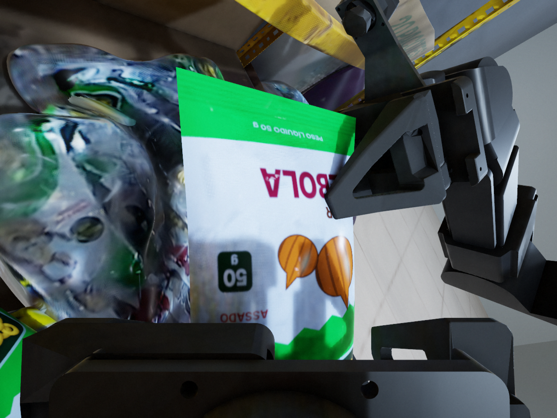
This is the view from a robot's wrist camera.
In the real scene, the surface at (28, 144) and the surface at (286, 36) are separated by 86 cm, point to point.
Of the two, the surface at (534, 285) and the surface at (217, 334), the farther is the surface at (534, 285).
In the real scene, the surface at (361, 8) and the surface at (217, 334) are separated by 19 cm, point to point.
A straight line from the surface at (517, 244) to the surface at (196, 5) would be 66 cm long.
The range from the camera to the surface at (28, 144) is 25 cm.
